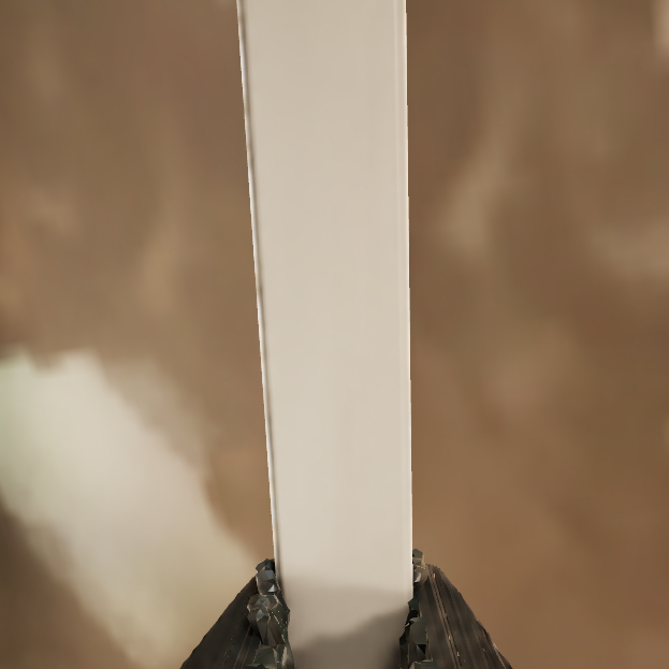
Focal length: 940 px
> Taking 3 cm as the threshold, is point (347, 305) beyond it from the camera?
yes
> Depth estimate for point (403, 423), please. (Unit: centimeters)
8.0
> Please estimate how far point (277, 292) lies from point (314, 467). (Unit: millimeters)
16
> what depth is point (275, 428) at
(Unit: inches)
3.1
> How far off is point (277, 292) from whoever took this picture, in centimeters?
7.6
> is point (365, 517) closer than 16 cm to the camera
yes
